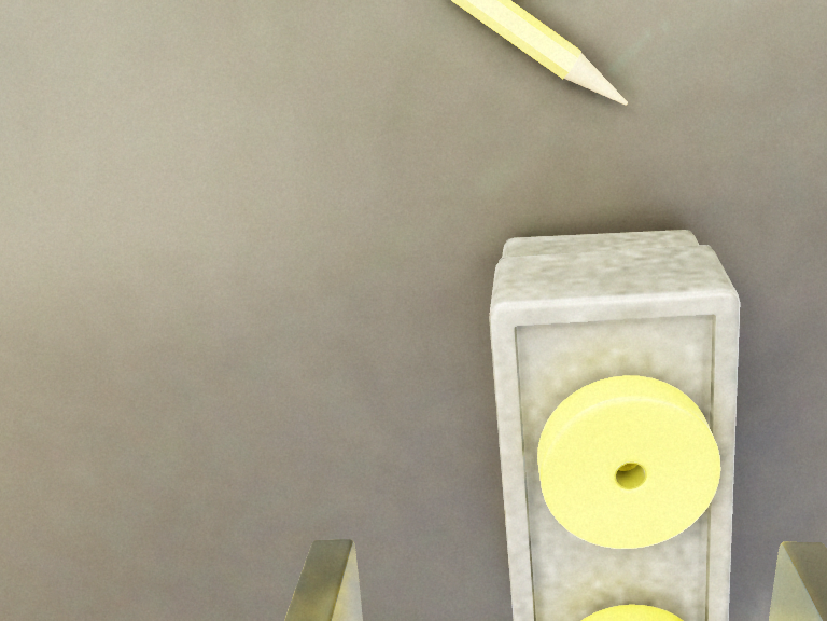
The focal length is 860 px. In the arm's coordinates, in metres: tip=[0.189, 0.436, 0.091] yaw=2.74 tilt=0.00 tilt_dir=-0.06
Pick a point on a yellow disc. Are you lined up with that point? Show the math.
Yellow disc: at (594, 473)
Where the gripper would land: (560, 481)
Offset right in the picture ≈ 0.007 m
Offset up in the picture ≈ 0.002 m
Picture right, in the arm's axes = (cos(yaw), sin(yaw)) = (cos(2.74), sin(2.74)) = (-0.920, 0.391)
Picture up, in the arm's axes = (-sin(yaw), cos(yaw)) = (-0.391, -0.920)
Move = offset right × picture right + offset up × picture up = 0.007 × (-0.920, 0.391) + 0.002 × (-0.391, -0.920) = (-0.007, 0.001) m
New position = tip + move = (0.189, 0.436) + (-0.007, 0.001) = (0.182, 0.437) m
Length of the move = √((-0.007)² + 0.001²) = 0.007 m
Lined up (within 0.02 m)? 0.007 < 0.02, so yes
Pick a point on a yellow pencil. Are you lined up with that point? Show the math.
Yellow pencil: at (557, 55)
Where the gripper would land: (560, 481)
Offset right in the picture ≈ 0.000 m
Offset up in the picture ≈ 0.076 m
Picture right, in the arm's axes = (cos(yaw), sin(yaw)) = (cos(2.74), sin(2.74)) = (-0.920, 0.391)
Picture up, in the arm's axes = (-sin(yaw), cos(yaw)) = (-0.391, -0.920)
Move = offset right × picture right + offset up × picture up = 0.000 × (-0.920, 0.391) + 0.076 × (-0.391, -0.920) = (-0.030, -0.070) m
New position = tip + move = (0.189, 0.436) + (-0.030, -0.070) = (0.159, 0.366) m
Length of the move = √((-0.030)² + (-0.070)²) = 0.076 m
Lined up (within 0.02 m)? 0.076 ≥ 0.02, so no
